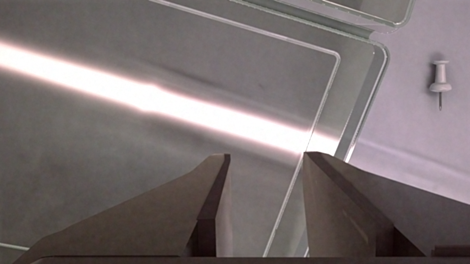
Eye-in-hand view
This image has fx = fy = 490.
### how far do the fingers have to go forward to get to the white pushpin located at column 436, row 86
A rough figure will do. Write numbers in words.
eight centimetres

### How far is the white pushpin located at column 436, row 86 displaced sideways from the gripper fingers? A rough figure will do. Write numbers in words.
right eight centimetres

### How should I move — left/right, up/down — so the gripper aims at pixel column 441, row 70? A rough figure will do. Write numbers in words.
right eight centimetres, then up three centimetres

### Please report the up or down distance, in the wrist camera image, between the gripper's pointing line and the white pushpin located at column 436, row 86. A rough figure will do. Write numbers in words.
up three centimetres

### I need to know whether pixel column 447, row 61 is less than 20 centimetres from the hand's fingertips. Answer yes or no.
yes

### Does the hand's line of travel pass pixel column 439, row 85 at a distance of 5 centimetres or less? Answer yes or no.
no

### What is the forward (approach-axis) distance from the jaw tips to pixel column 441, row 70? A rough figure will do. Write numbers in words.
eight centimetres

